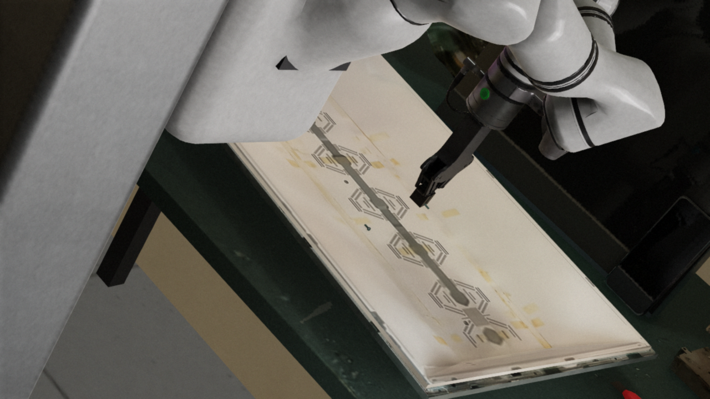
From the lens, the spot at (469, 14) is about 124 centimetres away.
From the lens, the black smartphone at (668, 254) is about 200 centimetres away.
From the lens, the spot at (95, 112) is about 133 centimetres away.
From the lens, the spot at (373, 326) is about 160 centimetres away.
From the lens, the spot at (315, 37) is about 136 centimetres away.
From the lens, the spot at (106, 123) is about 135 centimetres away.
